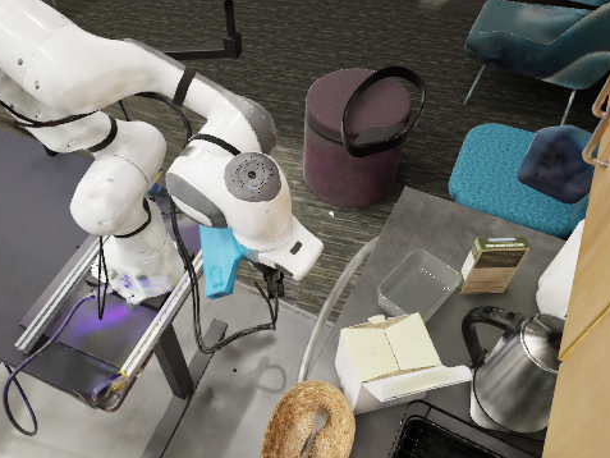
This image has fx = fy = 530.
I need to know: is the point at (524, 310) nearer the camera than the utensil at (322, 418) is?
No.

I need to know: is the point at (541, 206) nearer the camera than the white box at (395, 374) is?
No.

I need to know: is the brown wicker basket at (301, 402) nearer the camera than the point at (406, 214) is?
Yes.

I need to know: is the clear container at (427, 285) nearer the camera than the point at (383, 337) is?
No.

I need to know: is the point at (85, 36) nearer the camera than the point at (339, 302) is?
Yes.

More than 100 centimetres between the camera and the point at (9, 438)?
Yes.

